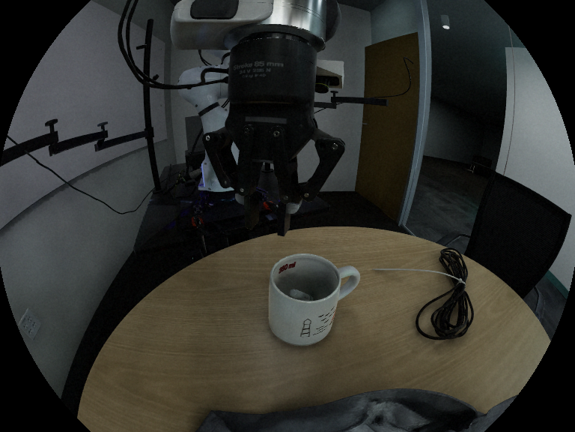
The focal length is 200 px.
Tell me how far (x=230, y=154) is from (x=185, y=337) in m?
0.271

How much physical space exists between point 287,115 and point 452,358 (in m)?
0.403

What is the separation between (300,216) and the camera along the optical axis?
0.591m

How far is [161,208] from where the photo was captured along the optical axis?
60.9 centimetres

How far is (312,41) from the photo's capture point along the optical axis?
0.118 meters

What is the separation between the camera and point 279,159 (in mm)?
160

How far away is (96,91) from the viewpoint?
2.323 ft

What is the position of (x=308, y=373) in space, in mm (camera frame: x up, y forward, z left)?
(-207, 207, -28)

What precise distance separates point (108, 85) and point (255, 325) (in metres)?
1.747

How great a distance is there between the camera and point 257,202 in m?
0.215

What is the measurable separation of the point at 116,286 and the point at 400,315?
168.7 centimetres

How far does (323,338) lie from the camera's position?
25.2 cm

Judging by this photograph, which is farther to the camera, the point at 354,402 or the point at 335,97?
the point at 335,97

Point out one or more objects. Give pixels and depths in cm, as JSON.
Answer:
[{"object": "chair", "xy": [511, 243], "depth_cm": 45.4}, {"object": "white mug", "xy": [296, 314], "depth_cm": 21.2}]

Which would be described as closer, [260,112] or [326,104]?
[260,112]

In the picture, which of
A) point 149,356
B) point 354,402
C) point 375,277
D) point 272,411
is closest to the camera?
point 354,402

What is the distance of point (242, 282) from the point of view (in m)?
0.358

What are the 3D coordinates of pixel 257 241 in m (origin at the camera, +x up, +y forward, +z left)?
(-0.061, 0.480, 0.072)
